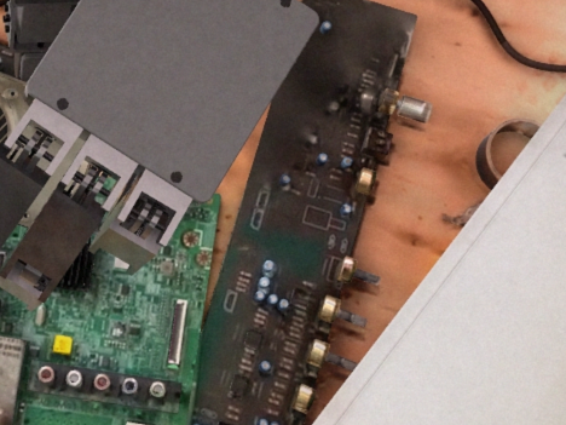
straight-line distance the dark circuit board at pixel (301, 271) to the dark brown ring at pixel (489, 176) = 4.9 in
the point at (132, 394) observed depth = 32.1 in
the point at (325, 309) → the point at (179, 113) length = 8.6 in
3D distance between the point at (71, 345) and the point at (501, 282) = 10.6 in
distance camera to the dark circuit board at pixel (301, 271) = 33.9 in
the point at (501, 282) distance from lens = 26.2 in
